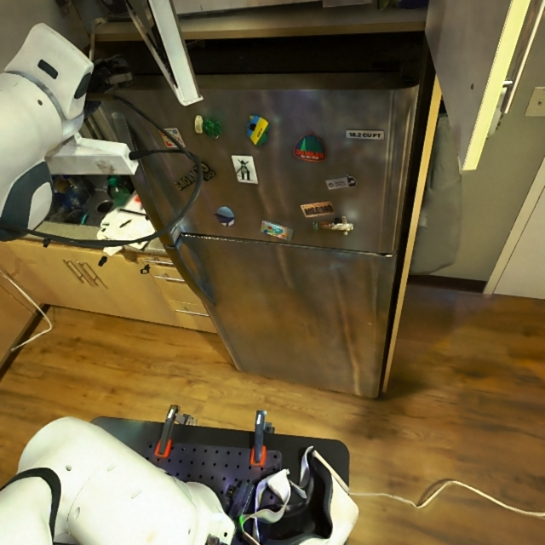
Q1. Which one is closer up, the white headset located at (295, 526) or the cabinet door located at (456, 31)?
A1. the cabinet door

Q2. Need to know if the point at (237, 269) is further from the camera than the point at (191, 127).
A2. yes

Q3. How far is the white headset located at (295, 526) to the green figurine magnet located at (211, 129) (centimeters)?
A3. 84.3 cm

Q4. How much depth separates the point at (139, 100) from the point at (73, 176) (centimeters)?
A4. 130.0 cm

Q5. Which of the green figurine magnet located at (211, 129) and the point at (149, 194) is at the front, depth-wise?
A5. the green figurine magnet located at (211, 129)

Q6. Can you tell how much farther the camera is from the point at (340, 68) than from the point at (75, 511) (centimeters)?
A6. 38.5 cm

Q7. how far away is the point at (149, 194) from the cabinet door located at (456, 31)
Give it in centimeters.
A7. 83.9 cm

